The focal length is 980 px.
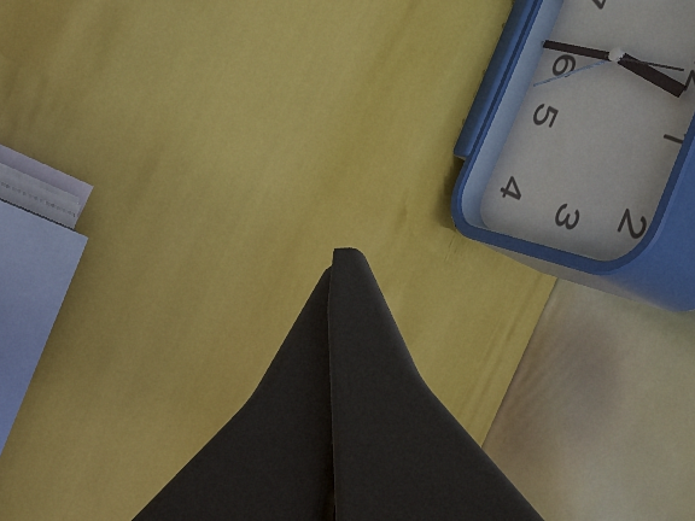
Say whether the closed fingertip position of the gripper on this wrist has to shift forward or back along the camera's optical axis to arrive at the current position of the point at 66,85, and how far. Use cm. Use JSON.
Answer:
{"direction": "forward", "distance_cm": 17.4}

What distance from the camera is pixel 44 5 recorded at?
0.286m

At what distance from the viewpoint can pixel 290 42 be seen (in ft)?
1.066

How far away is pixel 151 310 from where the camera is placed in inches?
12.58

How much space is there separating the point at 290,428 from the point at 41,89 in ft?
0.774

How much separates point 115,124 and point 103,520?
0.129 m

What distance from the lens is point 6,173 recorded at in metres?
0.284

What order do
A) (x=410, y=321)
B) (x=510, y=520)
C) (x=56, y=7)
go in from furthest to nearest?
(x=410, y=321), (x=56, y=7), (x=510, y=520)

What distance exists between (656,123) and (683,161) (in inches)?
1.10

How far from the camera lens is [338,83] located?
13.24 inches

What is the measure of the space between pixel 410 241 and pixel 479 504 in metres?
0.299

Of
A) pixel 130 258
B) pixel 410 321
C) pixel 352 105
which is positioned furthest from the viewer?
pixel 410 321

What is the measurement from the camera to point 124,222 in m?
0.310

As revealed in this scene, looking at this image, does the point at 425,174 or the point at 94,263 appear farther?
the point at 425,174

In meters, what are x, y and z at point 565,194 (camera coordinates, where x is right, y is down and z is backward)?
(0.072, -0.022, -0.324)

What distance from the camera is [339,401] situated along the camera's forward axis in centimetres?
7.9

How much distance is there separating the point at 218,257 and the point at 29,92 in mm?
79

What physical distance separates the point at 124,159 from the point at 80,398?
0.253ft

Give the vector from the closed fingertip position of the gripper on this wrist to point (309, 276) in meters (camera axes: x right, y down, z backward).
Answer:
(-0.013, 0.001, -0.226)

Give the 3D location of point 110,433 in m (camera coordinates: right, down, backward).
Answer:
(-0.077, 0.056, -0.321)

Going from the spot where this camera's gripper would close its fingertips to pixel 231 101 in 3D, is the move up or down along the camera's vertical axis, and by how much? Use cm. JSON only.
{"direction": "up", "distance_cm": 5.6}

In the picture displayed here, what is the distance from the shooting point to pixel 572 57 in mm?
344

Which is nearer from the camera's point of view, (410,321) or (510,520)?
(510,520)

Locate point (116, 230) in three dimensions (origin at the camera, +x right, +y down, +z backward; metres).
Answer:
(-0.072, -0.009, -0.309)

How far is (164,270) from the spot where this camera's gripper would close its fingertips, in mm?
208

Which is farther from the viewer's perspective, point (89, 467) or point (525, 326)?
point (525, 326)

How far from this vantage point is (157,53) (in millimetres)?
305
